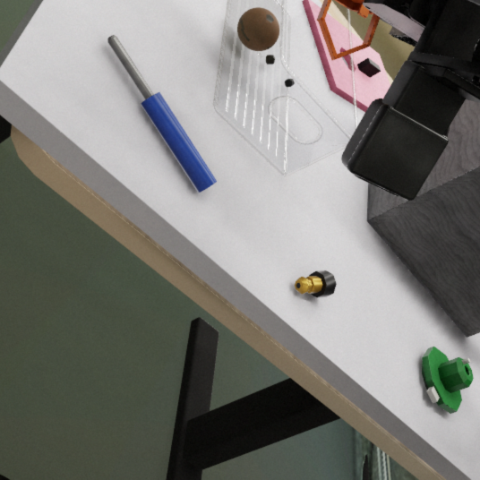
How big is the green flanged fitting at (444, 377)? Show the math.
Real size ~ 4.3 cm
Edge pixels: (421, 366), (464, 388)
Size in pixels = sqrt((464 - 421)**2 + (388 - 366)**2) = 48 px
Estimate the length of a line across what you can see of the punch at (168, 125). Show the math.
Real size ~ 11.6 cm
Edge pixels: (110, 36), (208, 187)
Size in pixels = sqrt((208 - 110)**2 + (187 - 36)**2) = 180 px
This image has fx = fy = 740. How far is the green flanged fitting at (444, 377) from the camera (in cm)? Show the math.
Depth = focal length * real size / size in pixels = 740 * 4.3 / 48 = 66.3 cm
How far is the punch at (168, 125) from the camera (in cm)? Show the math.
Depth = focal length * real size / size in pixels = 740 * 11.6 / 180 = 47.7 cm
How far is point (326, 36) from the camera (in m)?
0.582
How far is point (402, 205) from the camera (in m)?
0.702
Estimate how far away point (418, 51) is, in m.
0.426
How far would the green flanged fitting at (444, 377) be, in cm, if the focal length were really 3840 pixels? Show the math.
Depth = focal length * real size / size in pixels = 3840 * 4.3 / 48 = 344.0 cm
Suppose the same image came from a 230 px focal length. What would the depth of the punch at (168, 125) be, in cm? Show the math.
Depth = focal length * real size / size in pixels = 230 * 11.6 / 180 = 14.8 cm
